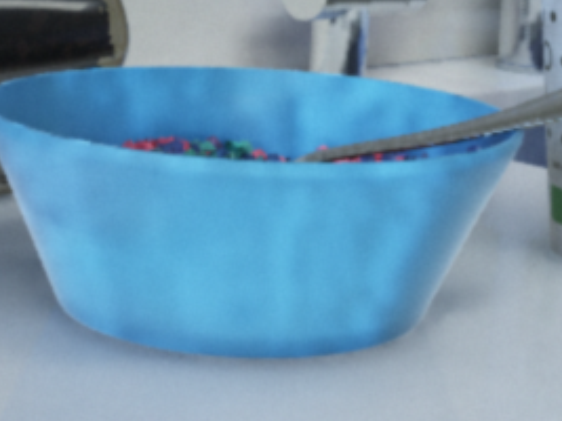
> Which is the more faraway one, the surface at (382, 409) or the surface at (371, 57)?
the surface at (371, 57)
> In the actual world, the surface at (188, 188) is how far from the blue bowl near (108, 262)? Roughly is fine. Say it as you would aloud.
four centimetres
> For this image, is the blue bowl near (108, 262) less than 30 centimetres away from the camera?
no
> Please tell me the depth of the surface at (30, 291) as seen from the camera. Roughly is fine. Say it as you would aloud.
fifty-eight centimetres
